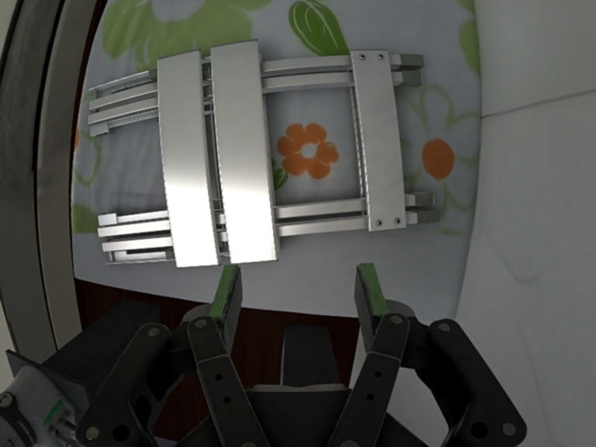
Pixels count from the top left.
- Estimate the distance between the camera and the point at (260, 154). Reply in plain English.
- The camera is 32.5 cm from the point at (260, 154).
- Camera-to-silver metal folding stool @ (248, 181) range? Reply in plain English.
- I'd estimate 33.0 cm.
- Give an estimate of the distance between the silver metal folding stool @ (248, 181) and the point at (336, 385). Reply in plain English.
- I get 26.6 cm.
